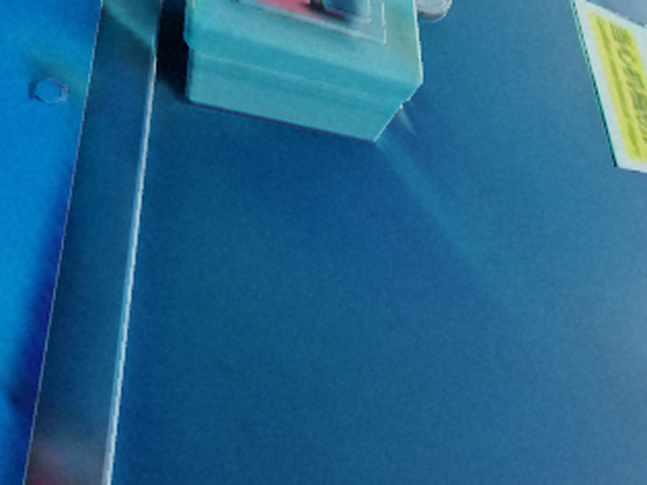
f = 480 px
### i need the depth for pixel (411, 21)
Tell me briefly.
In camera coordinates, pixel (411, 21) has a depth of 8.5 inches.

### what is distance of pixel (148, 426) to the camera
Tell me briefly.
Pixel (148, 426) appears at a camera distance of 7.0 inches.

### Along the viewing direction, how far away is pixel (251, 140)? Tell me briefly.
The depth of pixel (251, 140) is 9.1 inches.

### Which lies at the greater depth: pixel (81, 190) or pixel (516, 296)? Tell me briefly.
Of pixel (81, 190) and pixel (516, 296), the one sitting further away is pixel (516, 296).

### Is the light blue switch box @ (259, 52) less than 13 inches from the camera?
Yes.

